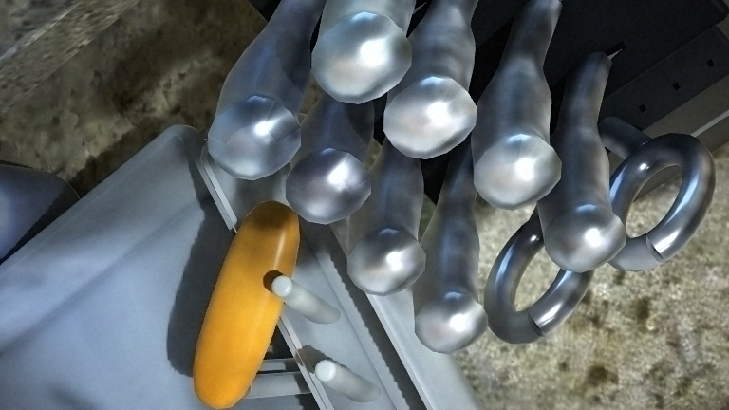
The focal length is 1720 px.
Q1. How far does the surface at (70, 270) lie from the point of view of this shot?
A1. 83.3 cm, roughly.

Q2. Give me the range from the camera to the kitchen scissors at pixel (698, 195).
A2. 53.9 cm or so.

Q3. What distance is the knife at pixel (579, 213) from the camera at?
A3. 47.4 cm from the camera.

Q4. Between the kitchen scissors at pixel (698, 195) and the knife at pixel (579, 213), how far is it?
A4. About 8.0 cm.

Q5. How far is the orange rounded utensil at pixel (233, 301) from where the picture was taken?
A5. 71.4 cm from the camera.

